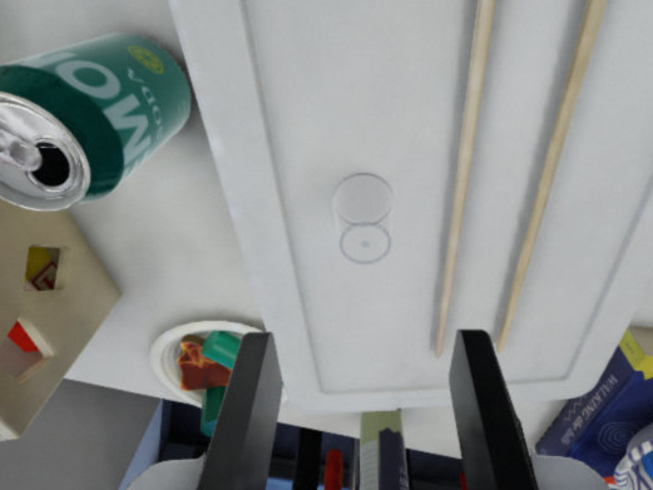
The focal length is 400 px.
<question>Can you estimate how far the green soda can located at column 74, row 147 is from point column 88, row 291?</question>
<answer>~8.5 inches</answer>
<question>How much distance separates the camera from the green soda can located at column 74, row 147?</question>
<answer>~7.1 inches</answer>
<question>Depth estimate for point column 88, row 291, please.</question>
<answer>~14.1 inches</answer>
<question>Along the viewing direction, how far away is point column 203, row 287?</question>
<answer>~15.3 inches</answer>
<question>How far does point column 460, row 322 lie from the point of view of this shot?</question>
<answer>~8.5 inches</answer>
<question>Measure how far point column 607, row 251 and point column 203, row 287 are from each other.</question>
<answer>~12.8 inches</answer>
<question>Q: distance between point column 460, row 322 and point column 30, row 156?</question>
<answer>~8.6 inches</answer>
